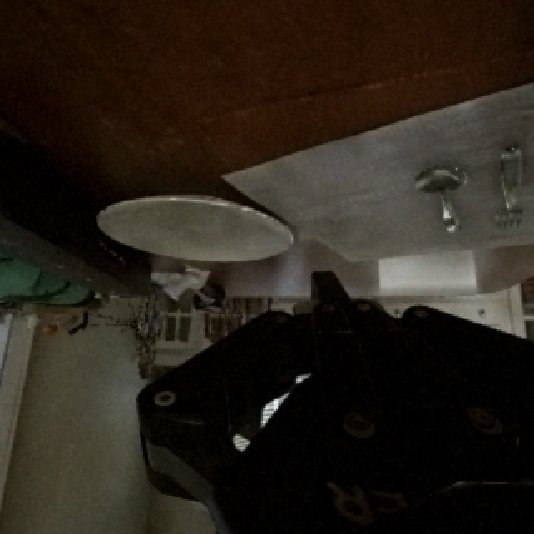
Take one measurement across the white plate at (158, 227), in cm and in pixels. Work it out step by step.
Physical size ≈ 21.0 cm
Opposite edges: (99, 227), (285, 227)
Size in pixels = 285 - 99 = 186 px
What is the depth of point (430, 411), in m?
0.080
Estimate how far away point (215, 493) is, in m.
0.068
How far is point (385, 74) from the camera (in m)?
0.203
